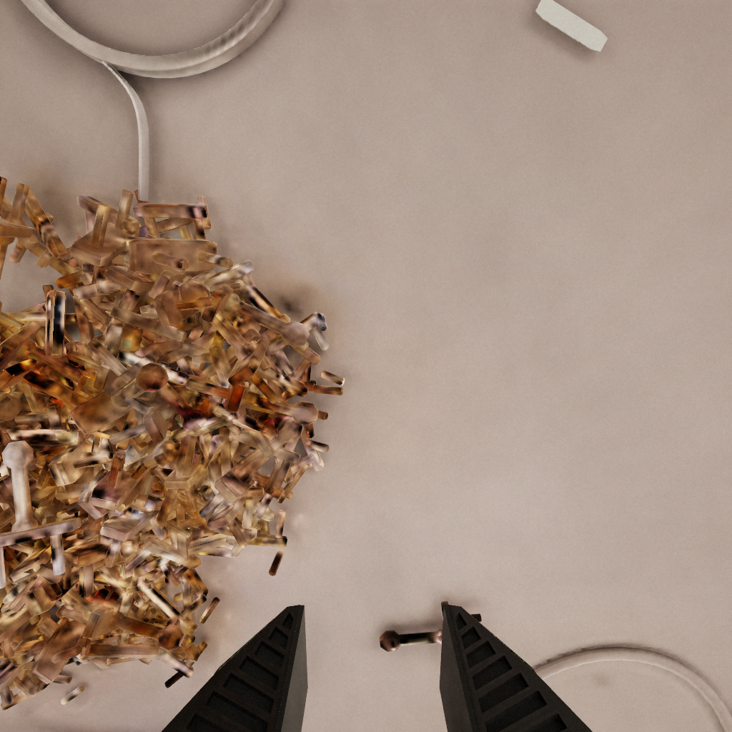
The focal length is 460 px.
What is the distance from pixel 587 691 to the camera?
19.2cm

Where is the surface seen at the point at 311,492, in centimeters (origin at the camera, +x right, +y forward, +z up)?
(-2.0, 16.7, -4.6)

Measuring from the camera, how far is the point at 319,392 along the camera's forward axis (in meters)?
0.150

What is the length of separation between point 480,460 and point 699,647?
12.6 centimetres

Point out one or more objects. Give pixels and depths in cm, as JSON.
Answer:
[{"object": "metal clasp", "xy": [386, 640], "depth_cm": 17.7}, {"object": "grey ring", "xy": [202, 58], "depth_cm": 12.5}]

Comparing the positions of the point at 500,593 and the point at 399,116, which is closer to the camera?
the point at 399,116

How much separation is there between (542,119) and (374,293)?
2.78 inches

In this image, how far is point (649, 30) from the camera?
12.8cm

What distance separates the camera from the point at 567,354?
0.502 feet

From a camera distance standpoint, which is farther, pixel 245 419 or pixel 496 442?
pixel 496 442

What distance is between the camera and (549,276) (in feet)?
0.480

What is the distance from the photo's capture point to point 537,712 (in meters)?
0.090

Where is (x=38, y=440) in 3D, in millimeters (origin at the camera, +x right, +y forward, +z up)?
(-99, 138, -23)

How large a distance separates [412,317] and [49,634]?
17.1 centimetres

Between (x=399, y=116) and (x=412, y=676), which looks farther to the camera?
(x=412, y=676)

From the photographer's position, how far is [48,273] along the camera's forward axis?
147mm

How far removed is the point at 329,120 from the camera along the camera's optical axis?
135mm

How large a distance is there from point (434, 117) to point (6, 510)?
180 mm
